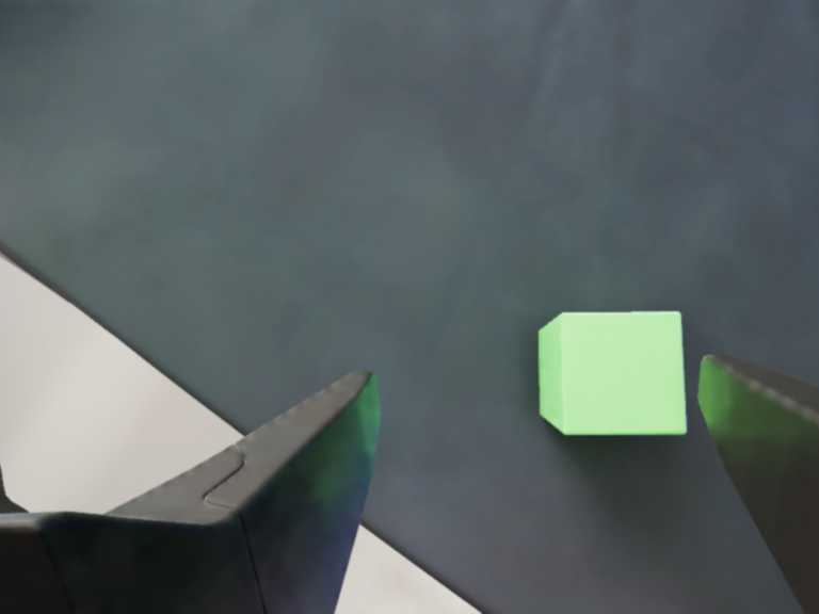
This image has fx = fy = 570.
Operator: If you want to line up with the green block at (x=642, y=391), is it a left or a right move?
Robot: Aligning the TCP with the green block at (x=642, y=391) requires a shift to the right.
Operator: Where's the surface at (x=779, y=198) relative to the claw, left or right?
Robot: With the gripper as reference, the surface at (x=779, y=198) sits to the right.
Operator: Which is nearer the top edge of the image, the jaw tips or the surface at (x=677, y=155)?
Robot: The surface at (x=677, y=155) is closer to the top edge than the jaw tips.
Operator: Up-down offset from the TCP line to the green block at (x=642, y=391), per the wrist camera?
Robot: From the hand camera's perspective, the green block at (x=642, y=391) is offset from the gripper centerline by 1.1 cm down.
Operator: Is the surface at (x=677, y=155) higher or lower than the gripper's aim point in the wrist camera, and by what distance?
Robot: Measured in the wrist cam image, the surface at (x=677, y=155)'s vertical distance from the end effector's aim line is 3.3 cm up.
